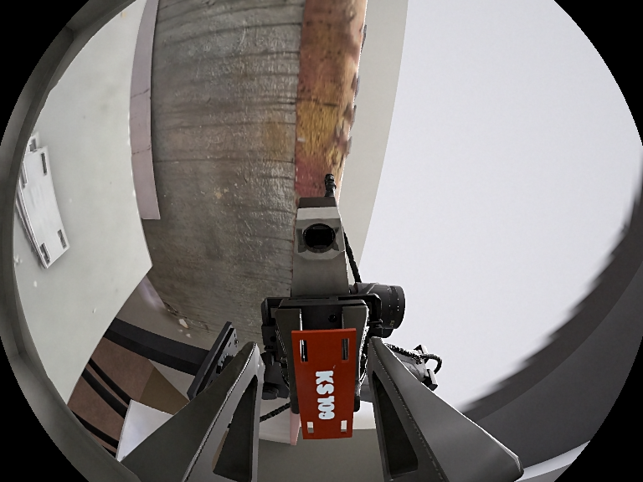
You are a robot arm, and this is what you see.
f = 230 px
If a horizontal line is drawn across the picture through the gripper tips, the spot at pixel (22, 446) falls below it.
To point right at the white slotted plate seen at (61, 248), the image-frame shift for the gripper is up.
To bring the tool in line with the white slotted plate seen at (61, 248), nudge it left.
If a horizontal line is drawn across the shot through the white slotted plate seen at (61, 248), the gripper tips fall below it.
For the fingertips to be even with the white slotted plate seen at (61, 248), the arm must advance 2.1 cm.
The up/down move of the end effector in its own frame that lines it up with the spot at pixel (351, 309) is 3.2 cm down.
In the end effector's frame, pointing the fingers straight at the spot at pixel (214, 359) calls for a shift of 19.0 cm to the left and 27.5 cm down.
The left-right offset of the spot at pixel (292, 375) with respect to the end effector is 1.2 cm to the left.
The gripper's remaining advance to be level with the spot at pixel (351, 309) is 6.0 cm.
